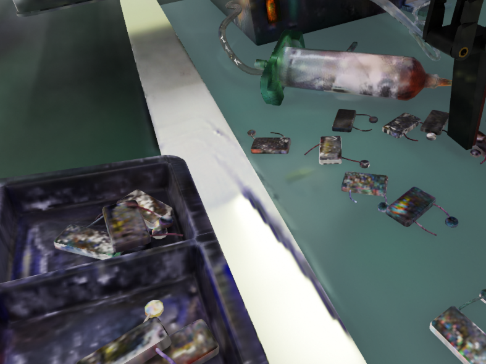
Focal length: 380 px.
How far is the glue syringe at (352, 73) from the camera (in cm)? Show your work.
Actual size ≈ 13.5 cm
Edges: (276, 66), (424, 80)
Size in the image = sqrt((424 - 276)^2 + (80 - 66)^2) = 149 px
Distance from the camera = focal length * actual size / size in the image = 380 * 13.5 / 149 = 34.4 cm
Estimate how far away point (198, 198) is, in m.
0.199
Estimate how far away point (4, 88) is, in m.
0.464
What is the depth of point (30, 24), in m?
0.672
